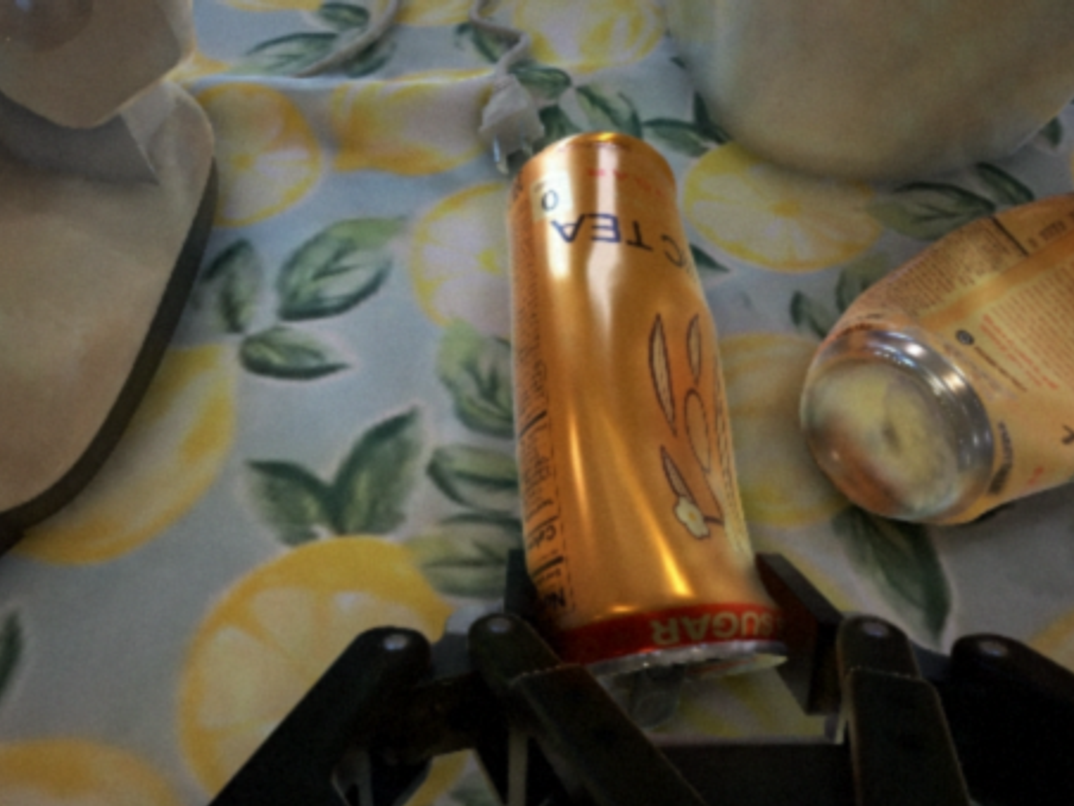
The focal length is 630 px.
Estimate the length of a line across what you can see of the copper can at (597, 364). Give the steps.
Real size ≈ 14.8 cm
Edge pixels: (544, 150), (679, 691)
Apparent size = sqrt((679 - 544)^2 + (691 - 150)^2) = 558 px
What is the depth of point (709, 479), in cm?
15.2
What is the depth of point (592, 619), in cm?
12.3
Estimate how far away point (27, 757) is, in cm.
15.4
